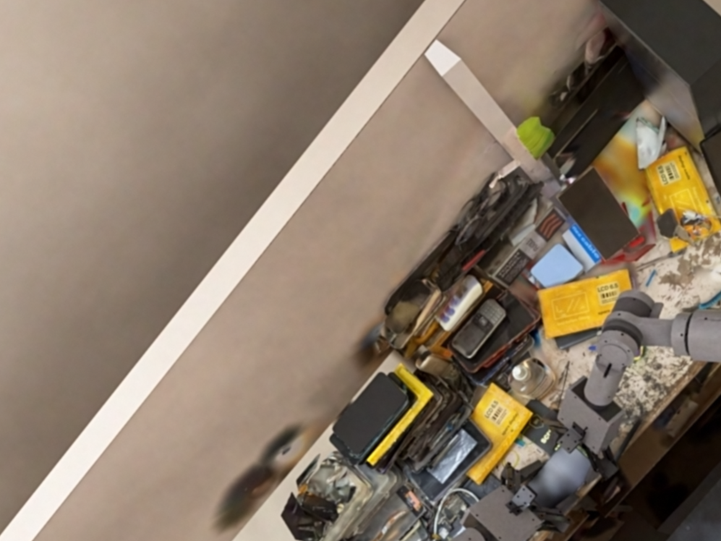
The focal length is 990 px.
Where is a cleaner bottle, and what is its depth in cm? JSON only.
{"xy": [532, 388], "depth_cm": 170.1}
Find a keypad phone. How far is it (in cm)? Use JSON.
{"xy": [492, 311], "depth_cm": 175.4}
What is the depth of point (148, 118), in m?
2.02
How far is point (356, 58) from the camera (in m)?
2.35
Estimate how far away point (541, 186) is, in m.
1.73
